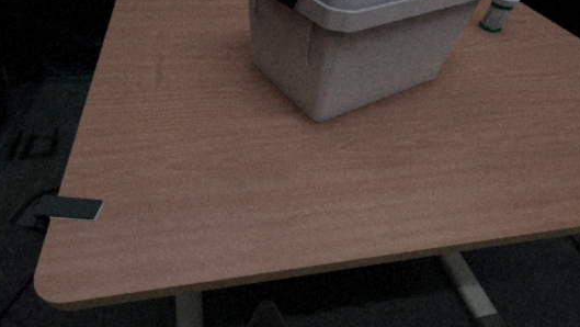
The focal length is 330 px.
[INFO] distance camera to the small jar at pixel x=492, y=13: 23.3 inches
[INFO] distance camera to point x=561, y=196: 13.7 inches
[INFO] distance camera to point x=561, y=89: 19.4 inches
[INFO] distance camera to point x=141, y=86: 15.9 inches
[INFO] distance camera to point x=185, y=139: 13.7 inches
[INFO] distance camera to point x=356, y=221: 11.8 inches
